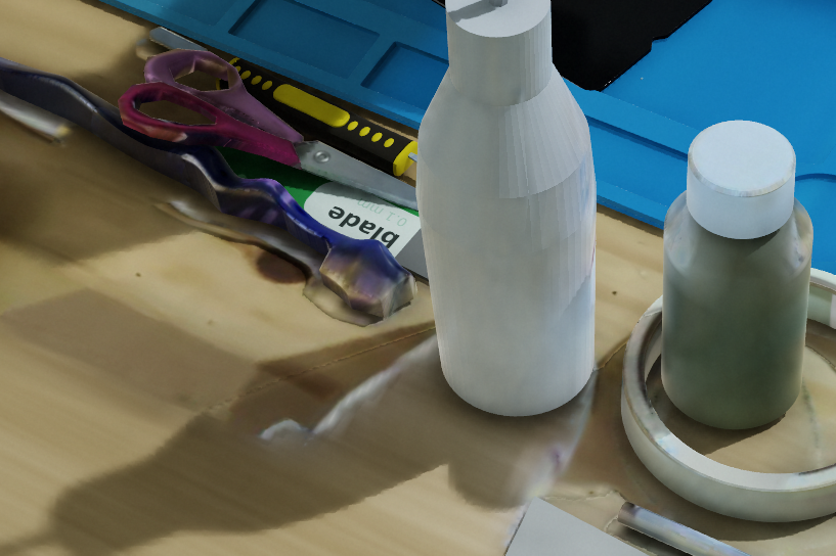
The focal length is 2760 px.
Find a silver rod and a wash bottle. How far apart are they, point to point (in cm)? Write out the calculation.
Silver rod: pixel (629, 513), depth ≈ 92.5 cm
Wash bottle: pixel (502, 222), depth ≈ 87.9 cm
Offset across the image ≈ 10.8 cm
Depth offset = 92.5 - 87.9 = 4.6 cm
Straight-line distance = √(offset across the image² + depth offset²) = √(10.8² + 4.6²) = 11.7 cm
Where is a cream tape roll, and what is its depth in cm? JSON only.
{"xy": [807, 490], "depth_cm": 91.3}
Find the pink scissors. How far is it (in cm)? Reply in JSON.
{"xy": [257, 130], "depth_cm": 104.3}
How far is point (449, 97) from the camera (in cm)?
86.8
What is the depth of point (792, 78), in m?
1.062
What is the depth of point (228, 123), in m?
1.041
